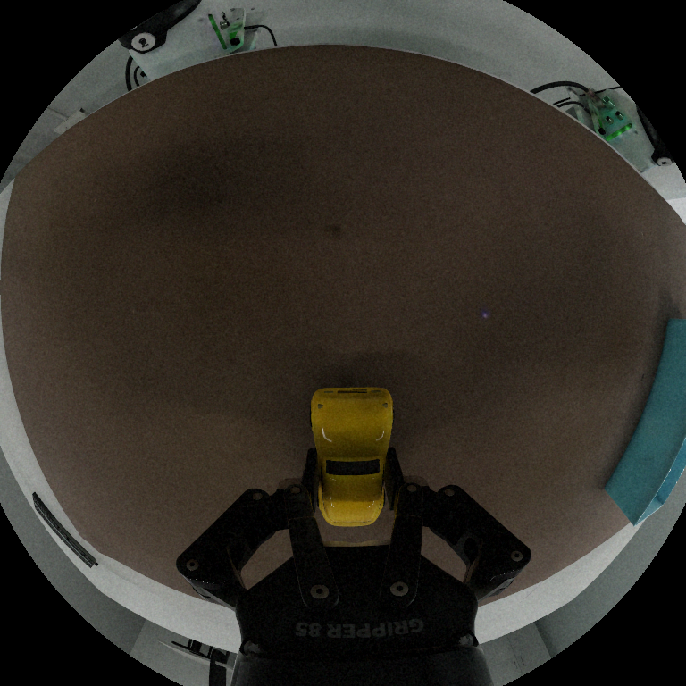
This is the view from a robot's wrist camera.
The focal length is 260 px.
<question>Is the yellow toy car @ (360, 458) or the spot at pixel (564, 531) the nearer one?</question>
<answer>yellow toy car @ (360, 458)</answer>
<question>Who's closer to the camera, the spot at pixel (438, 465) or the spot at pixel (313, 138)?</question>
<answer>spot at pixel (313, 138)</answer>
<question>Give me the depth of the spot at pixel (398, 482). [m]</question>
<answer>0.118</answer>
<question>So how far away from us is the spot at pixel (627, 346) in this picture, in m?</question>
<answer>0.178</answer>
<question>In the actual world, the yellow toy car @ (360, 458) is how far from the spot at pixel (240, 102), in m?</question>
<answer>0.271</answer>
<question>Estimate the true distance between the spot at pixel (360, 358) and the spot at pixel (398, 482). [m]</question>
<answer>0.086</answer>
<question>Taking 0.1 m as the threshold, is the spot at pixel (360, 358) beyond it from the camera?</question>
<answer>Yes</answer>
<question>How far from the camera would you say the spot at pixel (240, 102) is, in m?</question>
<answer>0.134</answer>
